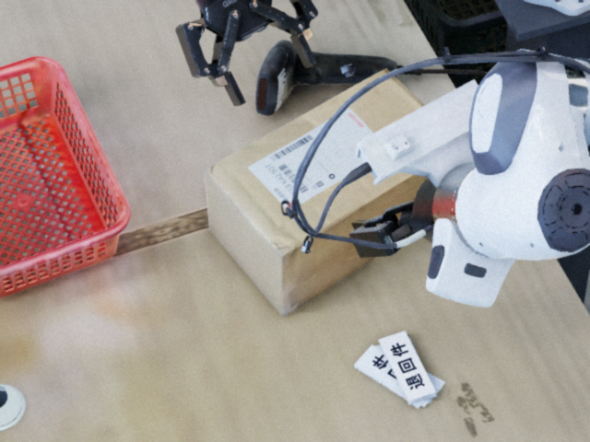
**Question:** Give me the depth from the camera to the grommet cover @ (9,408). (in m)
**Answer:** Estimated at 1.72 meters.

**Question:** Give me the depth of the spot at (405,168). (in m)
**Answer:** Estimated at 1.53 meters.

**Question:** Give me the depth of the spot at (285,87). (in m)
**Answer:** Estimated at 1.93 meters.

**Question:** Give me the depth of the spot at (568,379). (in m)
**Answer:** Estimated at 1.72 meters.

